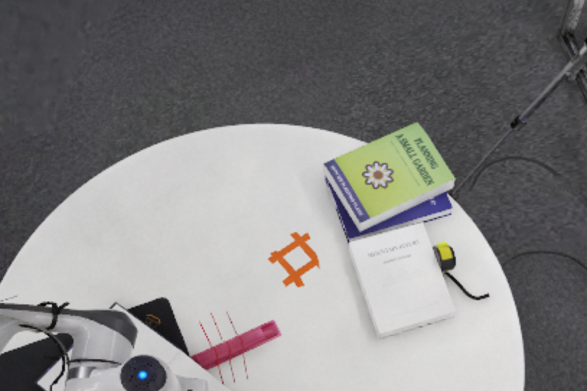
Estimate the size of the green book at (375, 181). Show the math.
Real span: about 26.1 cm
Edges: (339, 199), (438, 152)
Apparent span = sqrt((438 - 339)^2 + (199 - 152)^2) = 110 px
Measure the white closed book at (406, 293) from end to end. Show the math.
Real span: about 23.8 cm
Edges: (386, 232), (418, 328)
Apparent span = sqrt((418 - 386)^2 + (328 - 232)^2) = 101 px
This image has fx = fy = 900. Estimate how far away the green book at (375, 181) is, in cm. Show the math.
Depth = focal length * real span / apparent span = 900 * 26.1 / 110 = 213.5 cm
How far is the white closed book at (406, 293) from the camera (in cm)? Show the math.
Depth = focal length * real span / apparent span = 900 * 23.8 / 101 = 212.1 cm
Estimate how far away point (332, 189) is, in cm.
212.3
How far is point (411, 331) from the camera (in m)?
2.027
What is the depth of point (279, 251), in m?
2.084
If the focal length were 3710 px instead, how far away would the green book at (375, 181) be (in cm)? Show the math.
Depth = focal length * real span / apparent span = 3710 * 26.1 / 110 = 880.3 cm
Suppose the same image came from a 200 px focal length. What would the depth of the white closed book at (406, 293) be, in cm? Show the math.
Depth = focal length * real span / apparent span = 200 * 23.8 / 101 = 47.1 cm
